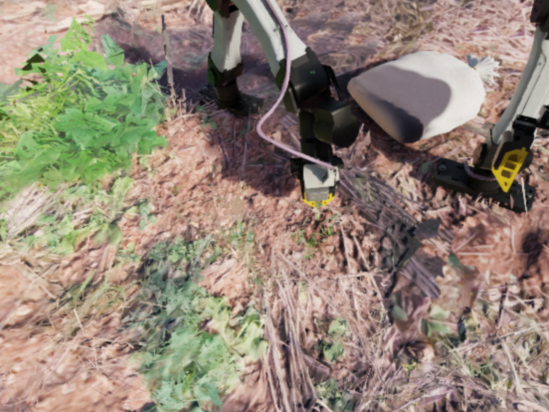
checking depth order, the green plant at 161,391 or the point at 543,278 nearer the camera? Answer in a sentence.
=> The green plant at 161,391 and the point at 543,278 differ in depth, and the closer of them is the green plant at 161,391.
What is the depth value of the point at 22,151? I need it in inches. Answer in a sentence.
=> The point at 22,151 lies at roughly 32.4 inches from the camera.
How far do you reckon the white bag at 441,97 is from the green plant at 161,391? I need it in inches. Answer in a sentence.
=> As the crow flies, the white bag at 441,97 to the green plant at 161,391 is 34.2 inches.
Please tell me the depth of the point at 340,42 as seen from the camera. I need it in inches. Answer in a sentence.
=> From where the picture was taken, the point at 340,42 is about 48.4 inches away.
how far behind the point at 330,168, depth-wise, is the point at 454,186? I need it in inches. Answer in a sentence.
=> From the camera, the point at 454,186 is more distant than the point at 330,168 by 6.6 inches.
How far off is the point at 462,206 from whoever took this picture? I need it in inches. Answer in a sentence.
=> The distance between the lens and the point at 462,206 is 31.2 inches.
